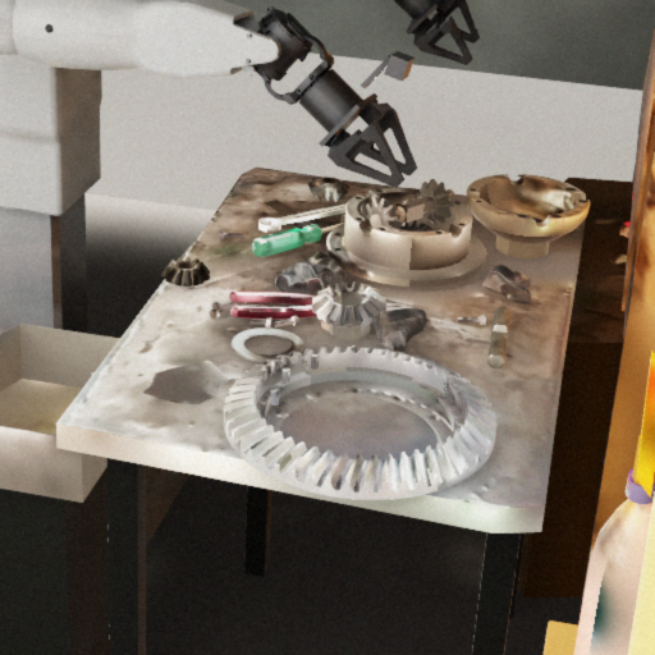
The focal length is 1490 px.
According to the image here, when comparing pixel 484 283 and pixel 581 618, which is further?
pixel 484 283

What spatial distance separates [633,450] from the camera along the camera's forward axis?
2.327 metres

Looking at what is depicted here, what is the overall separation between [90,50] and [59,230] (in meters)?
0.485

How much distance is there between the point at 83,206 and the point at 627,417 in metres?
0.901

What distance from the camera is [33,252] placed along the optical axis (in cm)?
223.4

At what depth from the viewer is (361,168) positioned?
1.736m

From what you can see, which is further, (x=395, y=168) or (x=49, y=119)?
(x=49, y=119)

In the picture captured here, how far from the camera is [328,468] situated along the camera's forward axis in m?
1.479

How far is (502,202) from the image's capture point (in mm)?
2072

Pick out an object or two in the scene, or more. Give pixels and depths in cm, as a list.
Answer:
- metallic round housing (554, 209): 206.1 cm
- ring gear (465, 443): 152.2 cm
- flat washer (298, 344): 175.4 cm
- pinion gear (179, 278): 186.6 cm
- notched metal shaft (499, 356): 172.3 cm

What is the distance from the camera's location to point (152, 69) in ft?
5.839

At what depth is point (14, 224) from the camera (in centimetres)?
222.1

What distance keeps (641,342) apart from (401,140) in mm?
625

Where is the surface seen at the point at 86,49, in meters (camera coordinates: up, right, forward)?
(0.333, -0.289, 1.786)

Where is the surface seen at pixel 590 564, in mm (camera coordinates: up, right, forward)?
(-254, 281, 1597)

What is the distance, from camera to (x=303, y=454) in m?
1.492

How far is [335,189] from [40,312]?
500 millimetres

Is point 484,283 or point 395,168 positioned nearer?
point 395,168
